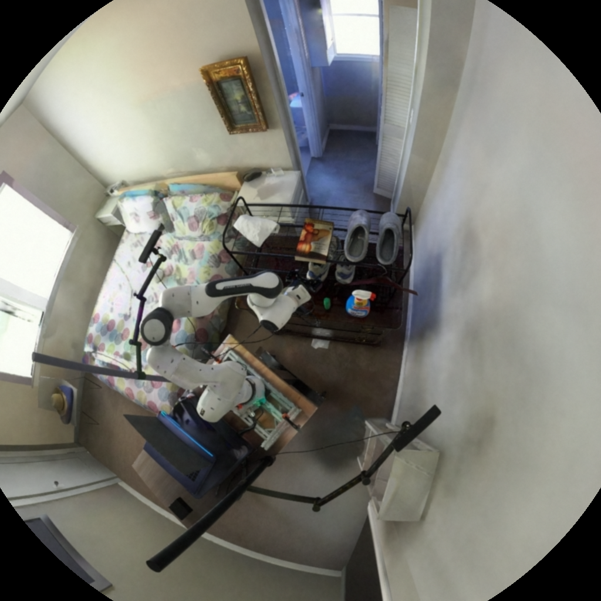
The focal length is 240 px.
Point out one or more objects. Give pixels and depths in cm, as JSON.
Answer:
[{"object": "grey slipper", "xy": [358, 242], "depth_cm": 97.3}, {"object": "thick book", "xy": [308, 242], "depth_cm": 101.0}, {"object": "wooden clothes hanger", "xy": [382, 279], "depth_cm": 100.9}, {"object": "white tissue", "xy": [262, 230], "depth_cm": 108.2}, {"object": "blue spray bottle", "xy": [354, 306], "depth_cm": 109.6}, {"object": "black shoe rack", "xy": [224, 246], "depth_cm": 104.1}]

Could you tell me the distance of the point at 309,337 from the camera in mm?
1913

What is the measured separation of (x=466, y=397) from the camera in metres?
0.721

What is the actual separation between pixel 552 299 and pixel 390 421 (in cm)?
166.3

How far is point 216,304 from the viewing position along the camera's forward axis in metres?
0.770

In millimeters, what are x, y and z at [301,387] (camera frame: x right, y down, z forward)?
(7, 665, 1782)

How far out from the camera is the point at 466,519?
0.404 metres

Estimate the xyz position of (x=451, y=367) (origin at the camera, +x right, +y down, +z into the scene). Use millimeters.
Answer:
(683, 301, 929)

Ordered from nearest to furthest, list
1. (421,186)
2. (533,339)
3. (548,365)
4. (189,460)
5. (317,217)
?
(548,365) < (533,339) < (189,460) < (421,186) < (317,217)

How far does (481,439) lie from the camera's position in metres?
0.534

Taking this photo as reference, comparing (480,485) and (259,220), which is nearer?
(480,485)

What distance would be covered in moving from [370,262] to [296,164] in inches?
45.79

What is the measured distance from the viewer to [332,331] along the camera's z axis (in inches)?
63.22

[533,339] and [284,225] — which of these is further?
[284,225]

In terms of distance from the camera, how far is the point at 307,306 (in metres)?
1.283

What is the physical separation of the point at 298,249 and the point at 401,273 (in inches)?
24.35

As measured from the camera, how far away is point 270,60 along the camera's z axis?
0.948m

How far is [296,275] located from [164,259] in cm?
65.6
